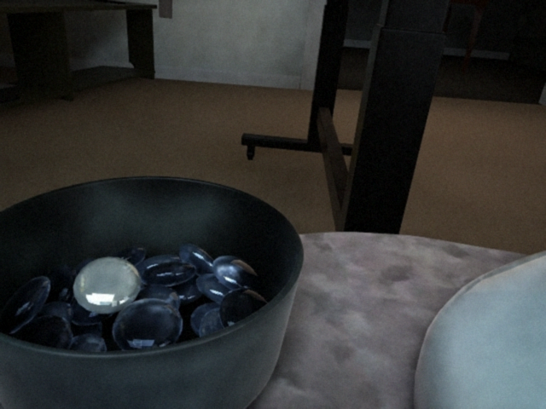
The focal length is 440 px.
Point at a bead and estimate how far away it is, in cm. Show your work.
Pixel: (242, 278)
Endpoints: (213, 270), (260, 275)
Apparent span = √((260 − 213)² + (275 − 270)²) = 47 px
Physical span ≈ 1.6 cm
Distance = focal length × physical span / apparent span = 440 × 1.6 / 47 = 15.0 cm
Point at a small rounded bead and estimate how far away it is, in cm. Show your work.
Pixel: (104, 293)
Endpoints: (73, 285), (140, 285)
Apparent span = 140 − 73 = 67 px
Physical span ≈ 1.8 cm
Distance = focal length × physical span / apparent span = 440 × 1.8 / 67 = 11.8 cm
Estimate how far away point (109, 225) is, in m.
0.16
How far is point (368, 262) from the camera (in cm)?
18.9
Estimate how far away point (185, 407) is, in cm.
9.6
